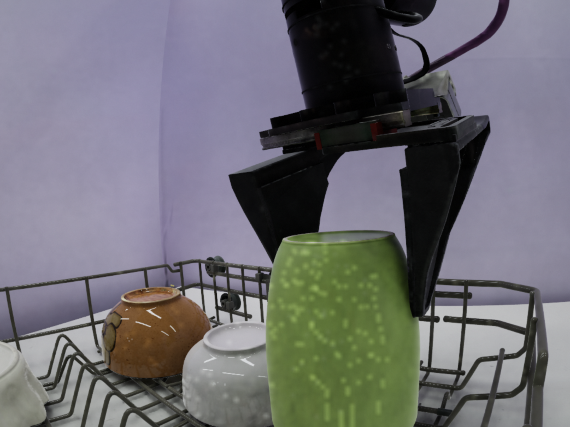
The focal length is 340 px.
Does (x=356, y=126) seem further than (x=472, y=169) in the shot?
No

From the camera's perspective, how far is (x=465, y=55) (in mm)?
449

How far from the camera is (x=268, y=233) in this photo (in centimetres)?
18.7

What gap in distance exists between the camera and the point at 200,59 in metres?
0.667

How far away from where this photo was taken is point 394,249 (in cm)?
14.4

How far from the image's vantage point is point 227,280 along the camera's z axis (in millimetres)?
430

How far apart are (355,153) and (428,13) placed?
34.0cm

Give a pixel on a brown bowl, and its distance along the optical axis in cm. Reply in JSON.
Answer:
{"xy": [169, 319], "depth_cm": 30.0}

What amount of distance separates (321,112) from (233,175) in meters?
0.063

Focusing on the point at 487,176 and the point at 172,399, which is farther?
the point at 487,176

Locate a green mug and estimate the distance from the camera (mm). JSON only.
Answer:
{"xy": [341, 366], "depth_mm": 128}

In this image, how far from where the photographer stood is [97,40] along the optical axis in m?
0.537

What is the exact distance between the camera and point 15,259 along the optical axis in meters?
0.414

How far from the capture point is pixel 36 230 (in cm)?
45.3

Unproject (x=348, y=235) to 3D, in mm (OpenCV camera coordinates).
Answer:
(34, 12, 178)

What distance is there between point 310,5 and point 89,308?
383 mm

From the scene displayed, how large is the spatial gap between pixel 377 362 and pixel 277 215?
0.095 meters

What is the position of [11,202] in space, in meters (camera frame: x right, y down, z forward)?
(-0.429, -0.014, 0.411)

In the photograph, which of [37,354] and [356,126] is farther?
[37,354]
